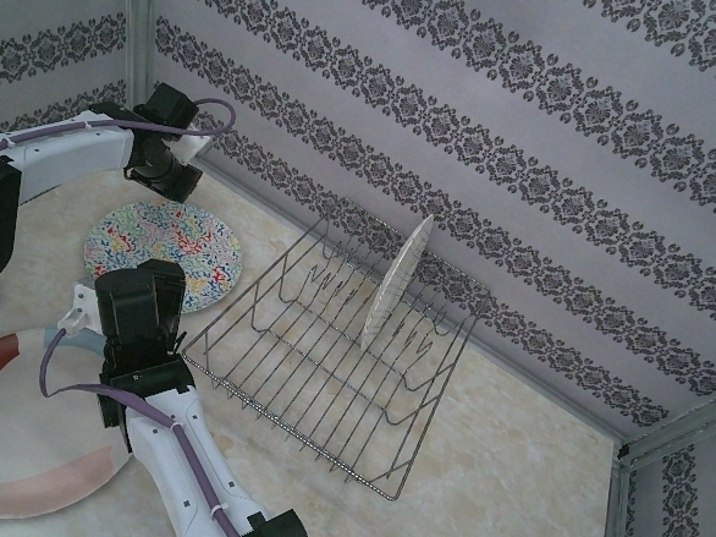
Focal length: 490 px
Q1. depth of the white plate seen at (413, 257)
Answer in centimeters. Roughly is fine. Tell me briefly.
A1. That's 91 cm.

Q2. Work out how far pixel (578, 456) is from the metal wire dish rack seen at (287, 429). Answer in centimeters. Roughly is fine. Tell me briefly.
A2. 57 cm

Q3. Does the camera see pixel (303, 129) at a greater distance than pixel (20, 296)?
A3. yes

Q4. Which is closest to the camera between pixel (578, 456) and the metal wire dish rack seen at (287, 429)? Tell me briefly.
A4. That would be the metal wire dish rack seen at (287, 429).

Q5. the depth at pixel (416, 442) (centimeters)? Roughly is fine. Tell me briefly.
A5. Around 79 cm.

